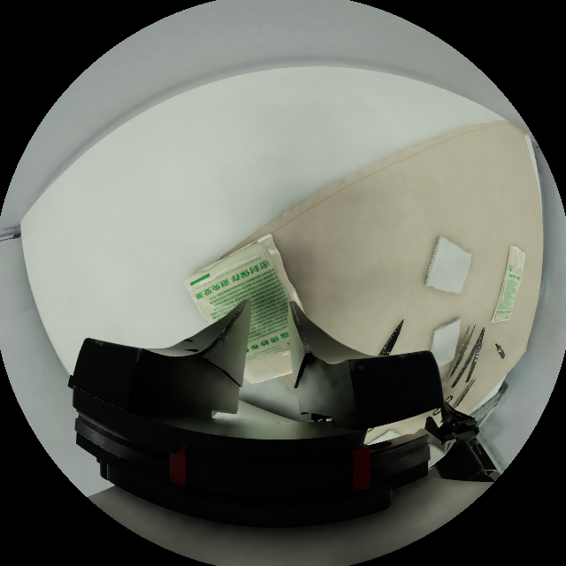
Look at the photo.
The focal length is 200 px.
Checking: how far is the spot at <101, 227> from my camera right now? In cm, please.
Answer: 15.2 centimetres.
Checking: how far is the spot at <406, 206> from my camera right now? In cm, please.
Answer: 15.3 centimetres.
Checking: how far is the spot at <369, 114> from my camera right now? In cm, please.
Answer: 12.9 centimetres.
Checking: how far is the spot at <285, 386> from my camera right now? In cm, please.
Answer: 21.2 centimetres.
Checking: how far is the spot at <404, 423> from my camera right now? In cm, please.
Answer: 25.5 centimetres.
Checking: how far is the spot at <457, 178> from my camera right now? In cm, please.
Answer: 14.1 centimetres.
